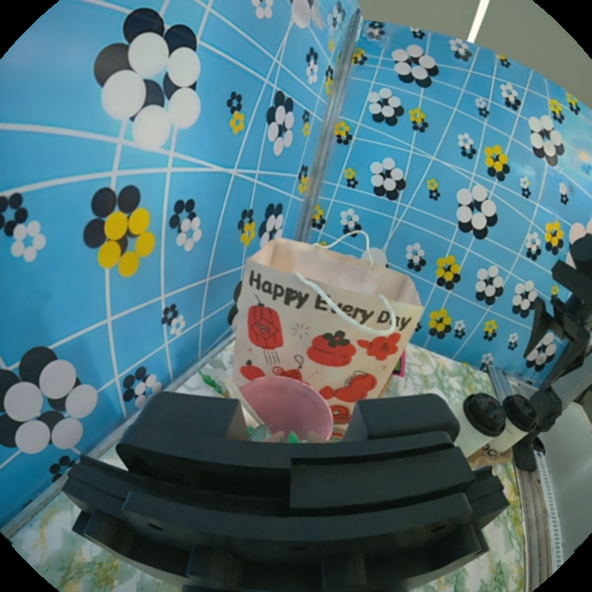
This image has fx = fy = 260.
**Which one is more in the foreground, the black cup lid at (480, 413) or the surface at (349, 57)?**
black cup lid at (480, 413)

**Distance of the surface at (482, 440) from the lens (millimeters)? Leave out the unit.**
283

**I want to know how far the surface at (462, 415) is from the camera. Answer in millimeters. Leave out the unit.**
322

